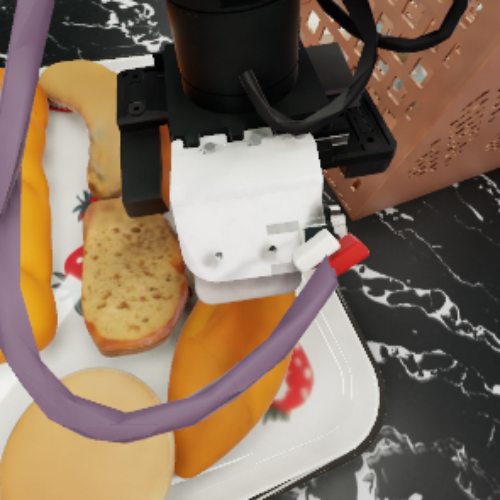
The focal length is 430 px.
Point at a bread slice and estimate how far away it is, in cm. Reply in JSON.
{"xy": [146, 263], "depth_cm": 28.4}
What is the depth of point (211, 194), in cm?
15.3
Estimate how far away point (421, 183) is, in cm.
34.6
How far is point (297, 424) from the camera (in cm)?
26.8
